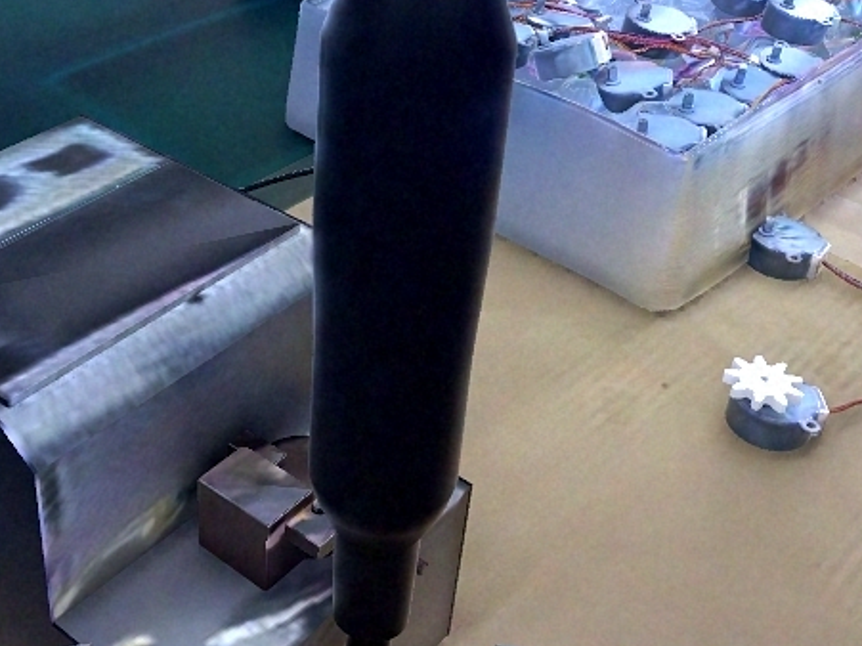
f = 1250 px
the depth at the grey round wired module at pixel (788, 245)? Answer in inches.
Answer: About 25.7in.
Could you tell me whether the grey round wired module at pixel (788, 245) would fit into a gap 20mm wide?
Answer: No.
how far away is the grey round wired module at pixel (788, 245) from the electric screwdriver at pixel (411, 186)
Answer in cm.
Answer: About 45.6cm, straight-line.
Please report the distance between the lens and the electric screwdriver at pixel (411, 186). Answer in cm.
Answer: 26.6cm from the camera.
